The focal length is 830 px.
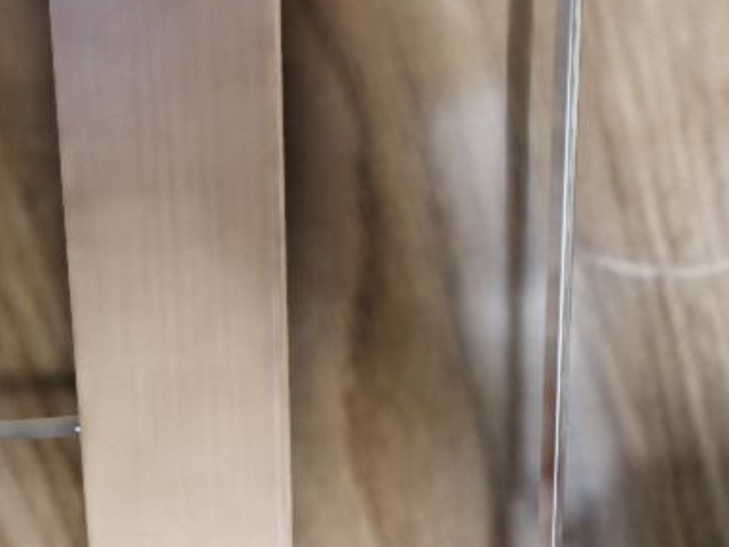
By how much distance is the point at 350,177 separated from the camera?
0.383ft

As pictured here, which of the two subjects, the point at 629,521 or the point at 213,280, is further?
the point at 629,521

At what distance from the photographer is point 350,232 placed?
118 mm

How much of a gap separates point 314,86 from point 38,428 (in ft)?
0.200

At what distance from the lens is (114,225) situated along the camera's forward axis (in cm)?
10.3

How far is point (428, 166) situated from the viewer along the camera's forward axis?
0.117m

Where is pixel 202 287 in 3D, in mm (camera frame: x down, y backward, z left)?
(2, -105, 21)

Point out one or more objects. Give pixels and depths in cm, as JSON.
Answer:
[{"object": "wooden hanger", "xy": [162, 150], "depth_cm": 10.2}]

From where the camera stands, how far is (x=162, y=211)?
0.339 feet

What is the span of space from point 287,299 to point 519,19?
0.164 feet

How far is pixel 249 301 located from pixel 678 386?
65mm

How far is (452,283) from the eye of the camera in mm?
120

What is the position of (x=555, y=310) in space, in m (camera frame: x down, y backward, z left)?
(0.005, -0.107, -0.024)

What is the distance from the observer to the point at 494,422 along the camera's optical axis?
0.124 meters

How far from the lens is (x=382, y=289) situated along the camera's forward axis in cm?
12.0

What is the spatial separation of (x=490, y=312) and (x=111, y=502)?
59 mm
